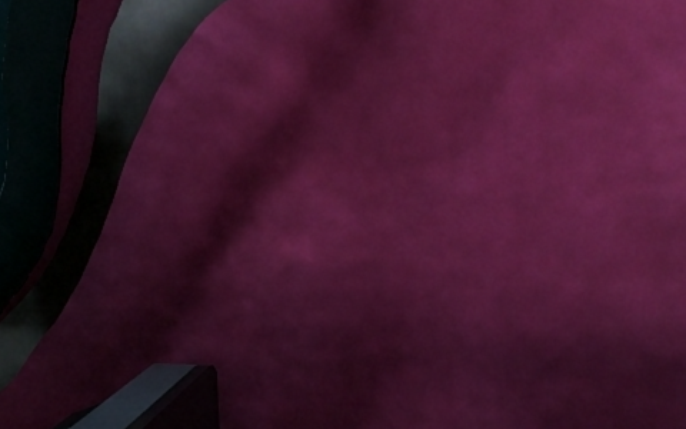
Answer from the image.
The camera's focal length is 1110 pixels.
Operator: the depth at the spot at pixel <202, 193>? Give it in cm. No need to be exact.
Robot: Approx. 13 cm
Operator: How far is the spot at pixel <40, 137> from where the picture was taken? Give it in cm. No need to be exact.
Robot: Approx. 11 cm
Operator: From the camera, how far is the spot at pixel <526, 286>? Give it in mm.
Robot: Approx. 110 mm
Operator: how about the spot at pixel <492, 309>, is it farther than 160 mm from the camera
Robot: No
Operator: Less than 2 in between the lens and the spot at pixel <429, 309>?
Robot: No
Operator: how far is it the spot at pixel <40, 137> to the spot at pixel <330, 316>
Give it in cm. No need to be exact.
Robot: Approx. 4 cm
